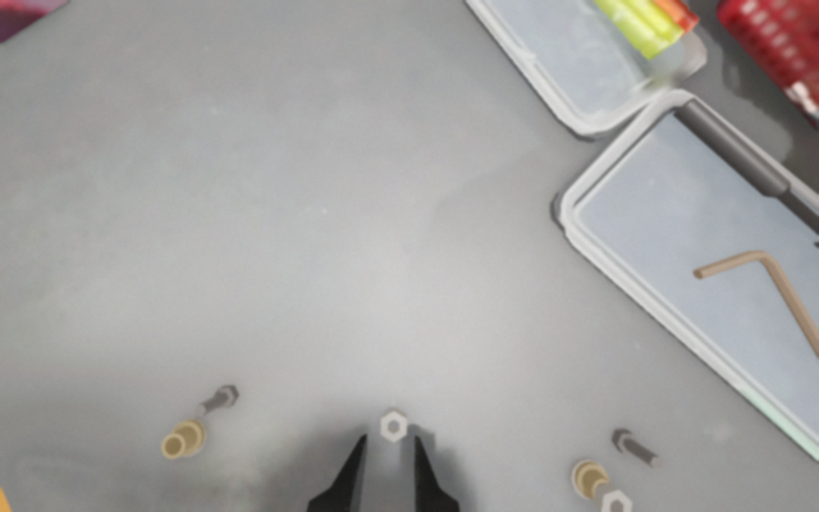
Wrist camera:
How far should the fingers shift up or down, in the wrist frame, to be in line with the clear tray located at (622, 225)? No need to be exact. Just 9 cm up.
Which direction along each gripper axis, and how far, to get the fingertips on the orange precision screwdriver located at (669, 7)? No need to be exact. 14 cm to the right, 20 cm up and 7 cm forward from the fingertips.
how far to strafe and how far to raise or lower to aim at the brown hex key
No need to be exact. About 18 cm to the right and 6 cm up.
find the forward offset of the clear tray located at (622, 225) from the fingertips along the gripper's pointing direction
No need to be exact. Approx. 4 cm.
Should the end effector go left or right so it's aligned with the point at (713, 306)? Easy: right.
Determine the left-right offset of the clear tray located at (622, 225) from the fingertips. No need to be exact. Something like 11 cm to the right.
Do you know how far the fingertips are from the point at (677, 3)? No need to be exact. 25 cm.
